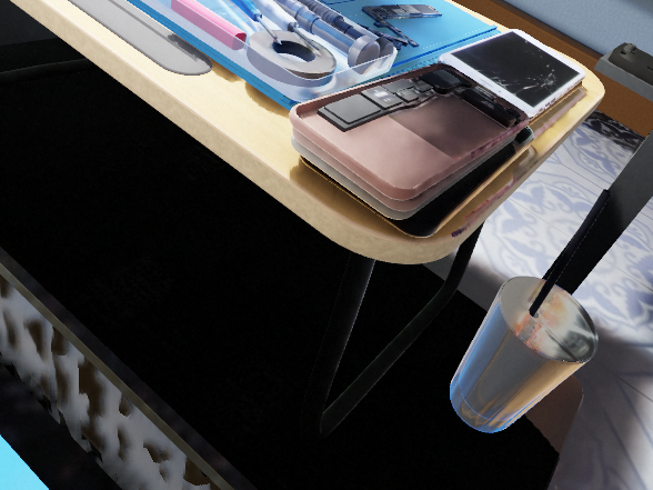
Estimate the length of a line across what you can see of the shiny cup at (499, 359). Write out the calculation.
True span: about 14.8 cm
Edges: (450, 400), (575, 298)
Span in pixels = sqrt((575 - 450)^2 + (400 - 298)^2) = 161 px
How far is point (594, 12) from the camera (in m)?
1.35
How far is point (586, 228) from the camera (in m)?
0.40
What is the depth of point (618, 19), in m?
1.32
